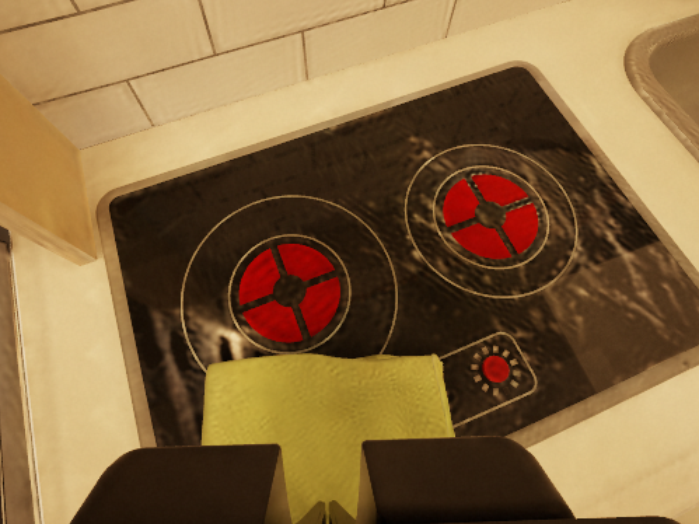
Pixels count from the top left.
Operator: Is the gripper going to be short of the surface at column 329, row 437 even after moving 2 inches in the direction it points? (yes/no)
Robot: No.
Operator: my fingertips and the surface at column 234, row 136, less than 10 inches apart? (yes/no)
Robot: Yes.
Operator: In the picture from the camera on the wrist, what's the up/down difference between the surface at column 329, row 437 and the gripper's direction line? (in inches) Tell me briefly.
Robot: Shift 0.4 inches up to line up.
